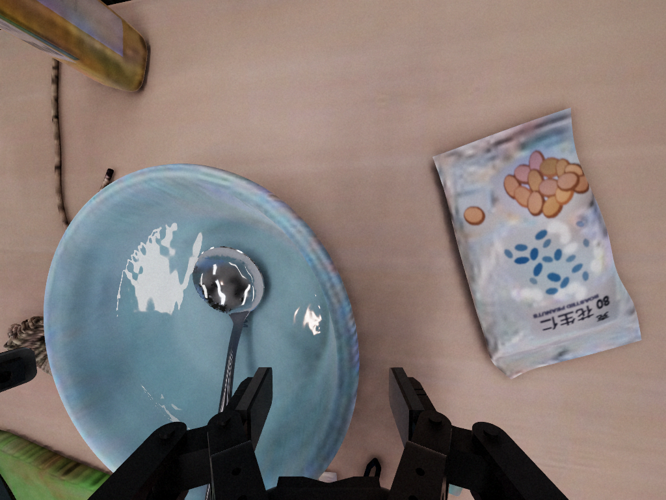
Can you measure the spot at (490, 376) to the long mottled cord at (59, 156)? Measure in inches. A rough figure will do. Roughly 21 in.
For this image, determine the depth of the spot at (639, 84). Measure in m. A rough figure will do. Roughly 0.19 m.
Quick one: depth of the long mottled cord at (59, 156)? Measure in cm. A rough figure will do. Roughly 31 cm.
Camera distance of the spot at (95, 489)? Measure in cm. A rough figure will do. Roughly 32 cm.
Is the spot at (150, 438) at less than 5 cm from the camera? No.
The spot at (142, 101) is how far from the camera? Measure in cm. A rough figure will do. Roughly 28 cm.
